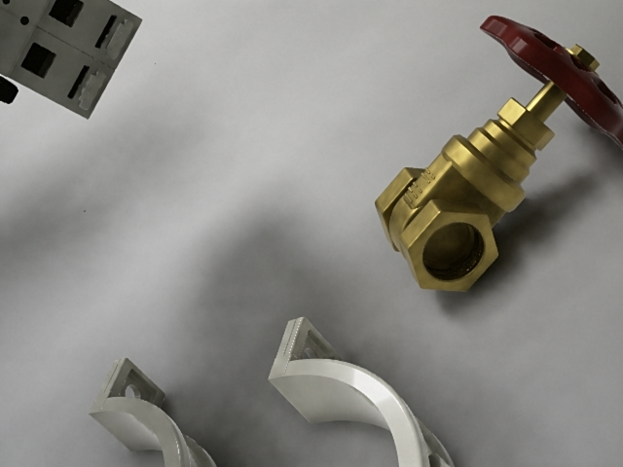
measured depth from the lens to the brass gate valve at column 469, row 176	29.9 cm
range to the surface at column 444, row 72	40.4 cm
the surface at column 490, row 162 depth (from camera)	29.9 cm
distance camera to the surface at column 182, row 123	51.9 cm
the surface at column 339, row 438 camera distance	29.8 cm
